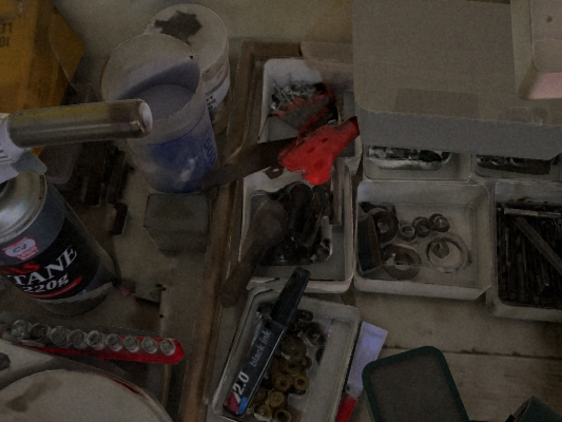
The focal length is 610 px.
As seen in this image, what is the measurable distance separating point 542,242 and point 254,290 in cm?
24.3

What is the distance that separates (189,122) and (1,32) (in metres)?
0.22

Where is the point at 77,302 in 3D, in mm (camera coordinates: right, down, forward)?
(-170, 76, 511)

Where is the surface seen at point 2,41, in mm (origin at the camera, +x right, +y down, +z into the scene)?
(-242, -147, 532)

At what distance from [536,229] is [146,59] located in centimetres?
35.3

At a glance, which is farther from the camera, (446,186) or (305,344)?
(446,186)

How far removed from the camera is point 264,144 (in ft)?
1.76

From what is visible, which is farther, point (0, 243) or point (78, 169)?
point (78, 169)

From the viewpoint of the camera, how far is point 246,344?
0.51 m

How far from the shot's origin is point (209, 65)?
1.667ft

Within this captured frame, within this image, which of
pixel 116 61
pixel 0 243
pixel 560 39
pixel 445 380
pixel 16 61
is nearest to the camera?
pixel 445 380

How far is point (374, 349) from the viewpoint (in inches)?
19.72

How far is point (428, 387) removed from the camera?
0.32m

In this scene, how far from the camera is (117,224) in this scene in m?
0.56

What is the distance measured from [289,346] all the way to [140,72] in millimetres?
247

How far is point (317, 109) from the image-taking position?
0.59 metres

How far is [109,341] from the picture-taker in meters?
0.44
